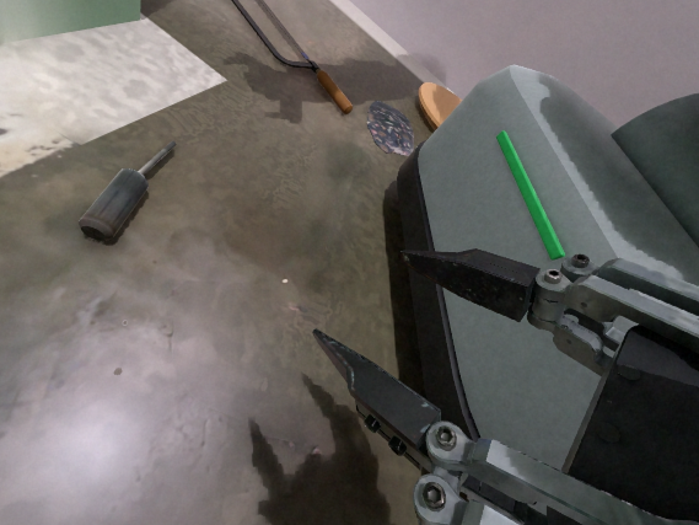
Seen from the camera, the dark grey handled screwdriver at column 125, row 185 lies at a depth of twelve inches.
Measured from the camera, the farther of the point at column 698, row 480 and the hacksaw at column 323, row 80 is the hacksaw at column 323, row 80.
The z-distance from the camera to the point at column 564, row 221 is ten inches.
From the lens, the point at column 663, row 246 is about nine inches away.
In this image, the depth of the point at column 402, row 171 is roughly nineteen inches.
